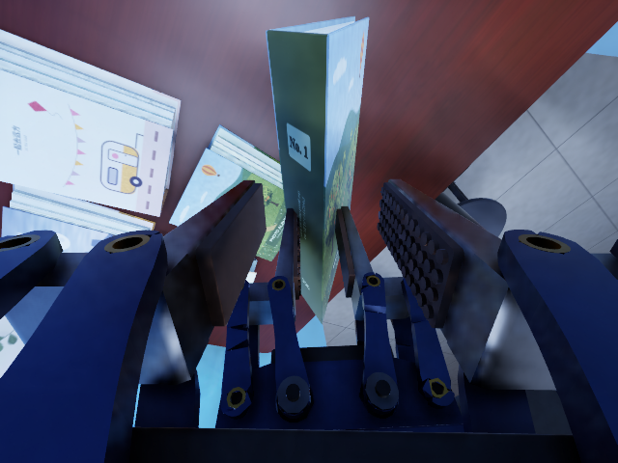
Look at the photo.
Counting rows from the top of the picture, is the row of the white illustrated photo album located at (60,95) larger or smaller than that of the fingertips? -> smaller
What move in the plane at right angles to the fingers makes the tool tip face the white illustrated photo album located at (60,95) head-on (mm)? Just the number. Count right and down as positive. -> -282, -53
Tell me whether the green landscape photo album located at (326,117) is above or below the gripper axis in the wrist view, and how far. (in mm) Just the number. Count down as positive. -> -33
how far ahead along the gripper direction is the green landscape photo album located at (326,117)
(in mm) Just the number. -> 6
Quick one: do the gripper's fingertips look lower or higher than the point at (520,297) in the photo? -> higher
